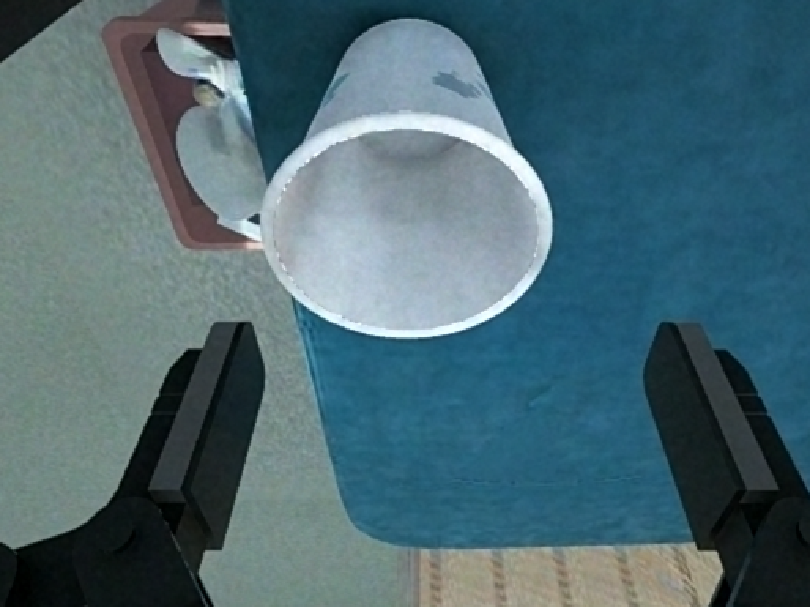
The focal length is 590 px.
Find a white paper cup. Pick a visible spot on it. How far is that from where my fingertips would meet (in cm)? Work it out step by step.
Where the fingertips would meet: at (454, 328), depth ≈ 13.2 cm
White paper cup: at (431, 169), depth ≈ 22.1 cm
Forward = object depth - fingertip depth = 22.1 - 13.2 = 8.9 cm
Right of the fingertips ≈ -0.6 cm
Down from the fingertips ≈ -4.4 cm
Distance = √(forward² + right² + down²) = √(8.9² + (-0.6)² + (-4.4)²) = 9.9 cm
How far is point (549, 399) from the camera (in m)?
0.34
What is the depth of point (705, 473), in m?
0.10
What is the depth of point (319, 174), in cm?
18.5
